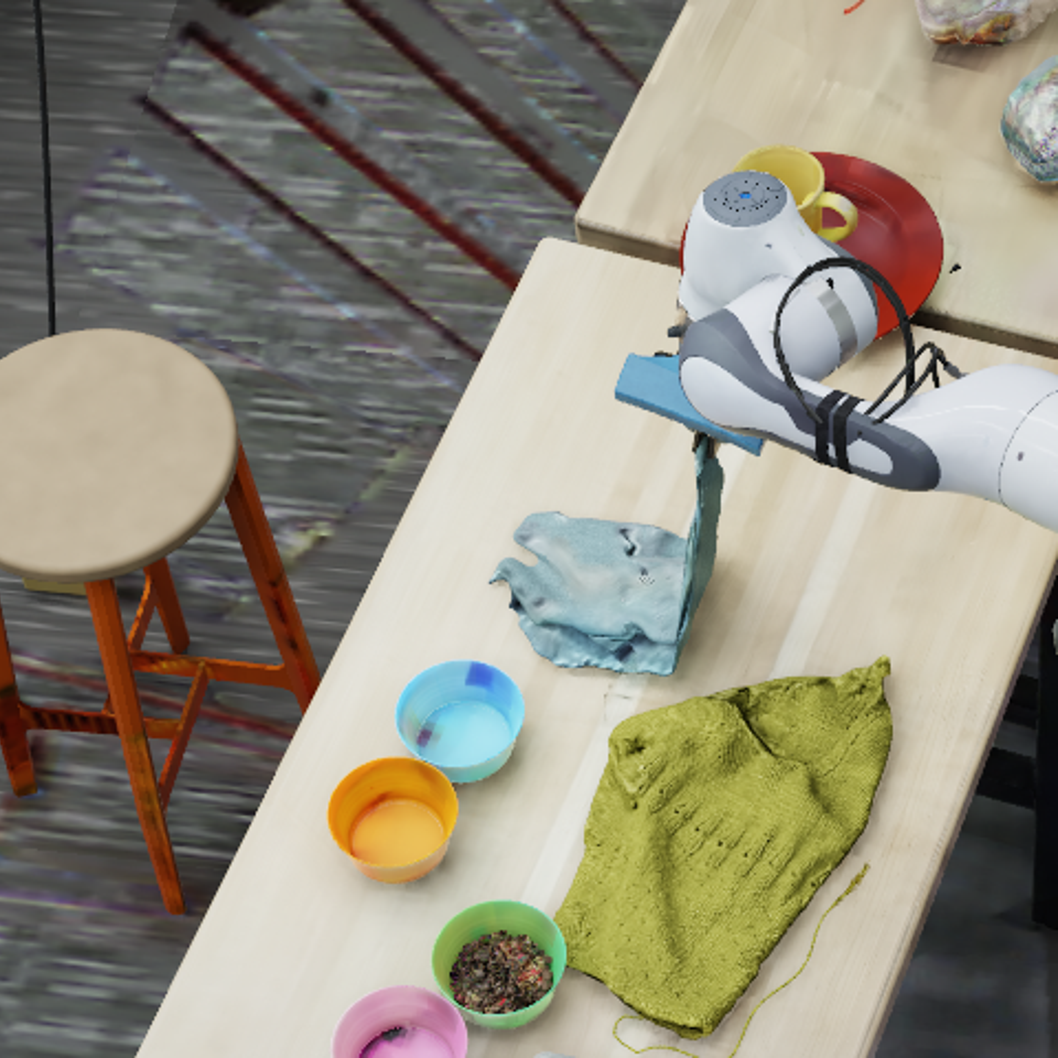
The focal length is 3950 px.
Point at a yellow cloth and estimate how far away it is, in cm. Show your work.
Position in the image: (702, 827)
Edges: (610, 732), (827, 879)
Size in pixels = √((827 - 610)² + (879 - 732)²) = 262 px
Physical size ≈ 24.4 cm
Depth = focal length · physical size / size in pixels = 3950 · 24.4 / 262 = 367.9 cm
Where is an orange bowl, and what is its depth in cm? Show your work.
Position in the image: (415, 807)
Edges: (370, 878), (410, 758)
Size in pixels = √((410 - 370)² + (878 - 758)²) = 126 px
Physical size ≈ 11.6 cm
Depth = focal length · physical size / size in pixels = 3950 · 11.6 / 126 = 363.7 cm
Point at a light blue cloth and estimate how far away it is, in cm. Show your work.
Position in the image: (646, 574)
Edges: (520, 630), (716, 542)
Size in pixels = √((716 - 520)² + (630 - 542)²) = 215 px
Physical size ≈ 20.3 cm
Depth = focal length · physical size / size in pixels = 3950 · 20.3 / 215 = 373.0 cm
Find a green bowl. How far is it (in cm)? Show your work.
Position in the image: (536, 922)
Edges: (455, 914), (546, 1006)
Size in pixels = √((546 - 455)² + (1006 - 914)²) = 129 px
Physical size ≈ 11.6 cm
Depth = focal length · physical size / size in pixels = 3950 · 11.6 / 129 = 355.2 cm
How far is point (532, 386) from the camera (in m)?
3.875
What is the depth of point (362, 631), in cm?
371.9
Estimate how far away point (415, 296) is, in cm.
520.4
